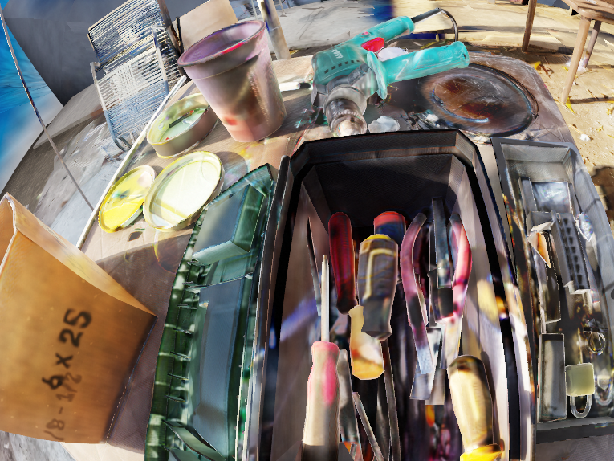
farther from lens, the pale yellow lid at (x=166, y=195) or the rectangular block at (x=547, y=384): pale yellow lid
nearer the camera, the shallow round tin at (x=195, y=134) or the open brown box at (x=80, y=336): open brown box
sensor-to-point (x=250, y=421) distance (millimeters): 132
farther item, the teal electric drill at (x=355, y=59) vs the yellow round lid at (x=123, y=208): yellow round lid
distance from camera to point (x=608, y=352) (millimeters): 148
point (x=473, y=432) z-depth (millimeters): 117
point (x=305, y=365) z-depth (millimeters): 197
